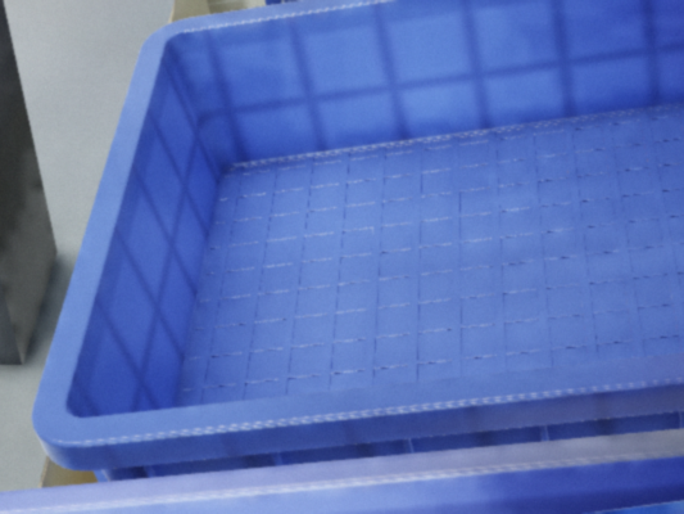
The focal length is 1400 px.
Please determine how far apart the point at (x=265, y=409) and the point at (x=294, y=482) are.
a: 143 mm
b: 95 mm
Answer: a
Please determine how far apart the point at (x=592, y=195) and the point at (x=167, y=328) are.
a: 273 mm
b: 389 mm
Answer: a
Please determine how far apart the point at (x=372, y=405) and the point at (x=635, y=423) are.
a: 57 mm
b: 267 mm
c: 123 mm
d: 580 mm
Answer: c
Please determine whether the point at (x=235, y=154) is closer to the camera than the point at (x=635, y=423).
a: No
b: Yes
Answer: a
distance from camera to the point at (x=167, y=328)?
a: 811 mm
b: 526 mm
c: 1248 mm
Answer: a
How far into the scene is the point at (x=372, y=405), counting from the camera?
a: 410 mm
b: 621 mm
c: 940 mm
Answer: b
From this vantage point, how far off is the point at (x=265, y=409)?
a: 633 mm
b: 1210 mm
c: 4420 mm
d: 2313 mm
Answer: a
